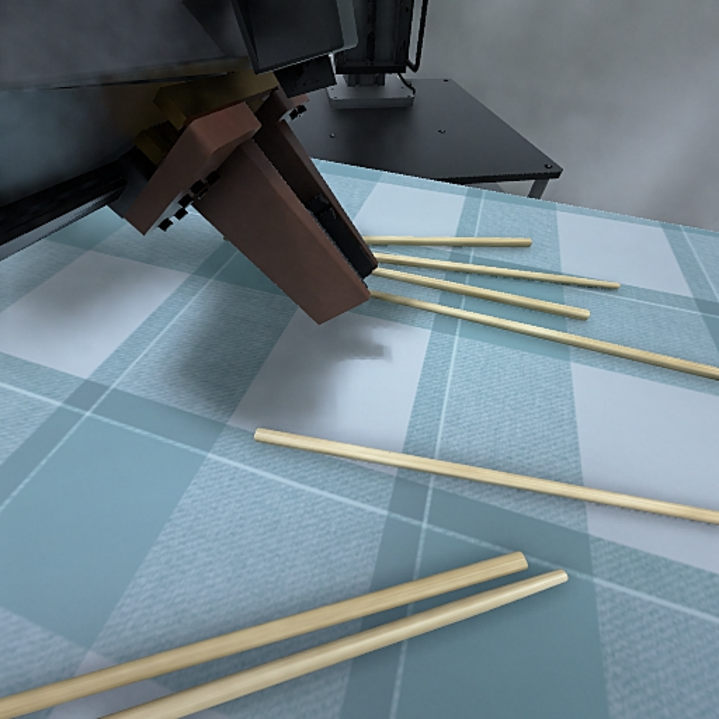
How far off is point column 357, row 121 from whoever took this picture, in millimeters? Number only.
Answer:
571
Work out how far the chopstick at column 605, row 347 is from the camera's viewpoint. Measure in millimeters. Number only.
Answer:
154
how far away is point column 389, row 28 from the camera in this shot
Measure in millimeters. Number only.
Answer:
587
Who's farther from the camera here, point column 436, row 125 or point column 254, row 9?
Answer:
point column 436, row 125
